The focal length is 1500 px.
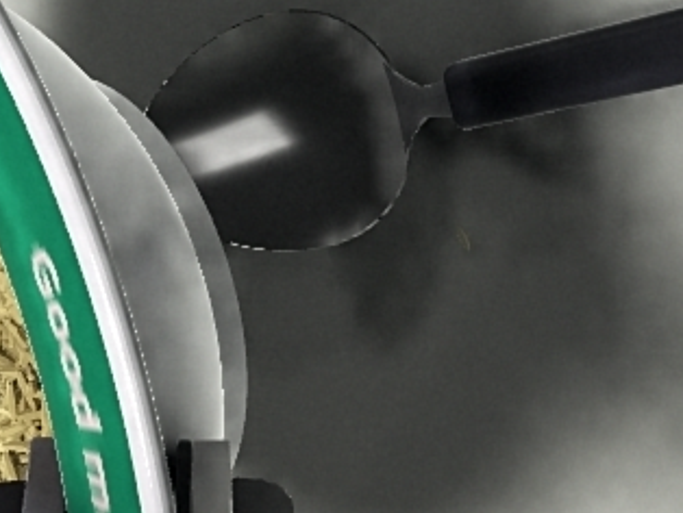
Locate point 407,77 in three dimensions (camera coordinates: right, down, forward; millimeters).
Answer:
(11, -31, 264)

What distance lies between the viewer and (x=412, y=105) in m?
0.258

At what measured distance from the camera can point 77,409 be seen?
15.4 centimetres

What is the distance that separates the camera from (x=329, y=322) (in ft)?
0.978

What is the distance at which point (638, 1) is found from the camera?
0.227 metres

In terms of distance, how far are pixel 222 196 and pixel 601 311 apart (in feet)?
0.258

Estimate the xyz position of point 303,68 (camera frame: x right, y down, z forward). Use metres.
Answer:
(-0.007, -0.034, 0.277)

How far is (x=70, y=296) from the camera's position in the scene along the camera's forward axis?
15.0 cm

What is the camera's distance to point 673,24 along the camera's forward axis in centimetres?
20.9

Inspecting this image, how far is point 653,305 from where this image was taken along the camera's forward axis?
0.239m

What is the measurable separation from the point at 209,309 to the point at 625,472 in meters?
0.087

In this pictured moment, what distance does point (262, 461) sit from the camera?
32.8 cm
